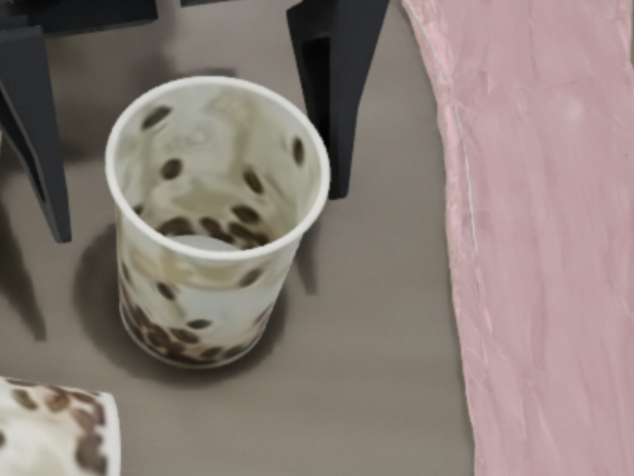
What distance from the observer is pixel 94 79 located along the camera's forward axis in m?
0.957

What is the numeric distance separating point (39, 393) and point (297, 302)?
138 mm

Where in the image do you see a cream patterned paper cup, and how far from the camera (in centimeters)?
[188,263], 81.7 centimeters

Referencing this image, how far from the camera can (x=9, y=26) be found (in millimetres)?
816

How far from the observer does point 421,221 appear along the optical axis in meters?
0.939

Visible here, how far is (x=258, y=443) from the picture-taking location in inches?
34.35

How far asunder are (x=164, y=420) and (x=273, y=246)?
9.7cm

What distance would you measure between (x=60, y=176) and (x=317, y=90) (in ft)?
0.357

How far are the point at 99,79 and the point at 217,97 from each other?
0.115 metres

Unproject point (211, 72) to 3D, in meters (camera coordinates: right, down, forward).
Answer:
(-0.043, -0.067, 0.967)

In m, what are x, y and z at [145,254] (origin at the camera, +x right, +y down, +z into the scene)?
(-0.059, 0.006, 0.828)

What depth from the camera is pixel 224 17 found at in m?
0.984

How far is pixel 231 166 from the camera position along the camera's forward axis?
882 mm

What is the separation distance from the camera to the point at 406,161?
95.5cm

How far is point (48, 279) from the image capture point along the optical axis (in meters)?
0.900
